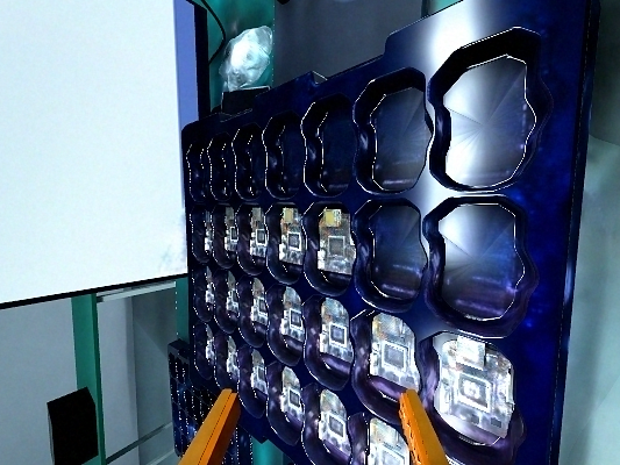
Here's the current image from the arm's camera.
Question: I'd like to know which is nearer the camera: the dark tray @ (312, 145) or the clear bag @ (253, 52).
A. the dark tray
B. the clear bag
Answer: A

Question: Depth of the surface at (434, 227) from the viewer?
A. 15.4 cm
B. 9.2 cm
Answer: A

Question: Which sits in front relative to the camera, the surface at (571, 193) or the surface at (34, 167)?
A. the surface at (34, 167)
B. the surface at (571, 193)
Answer: B

Question: Which is nearer to the camera, would you say: the surface at (118, 173) or the surface at (333, 171)?
A. the surface at (333, 171)
B. the surface at (118, 173)
Answer: A

Question: The surface at (458, 198) vs the surface at (171, 36), which is nearer the lens?
A. the surface at (458, 198)
B. the surface at (171, 36)
Answer: A

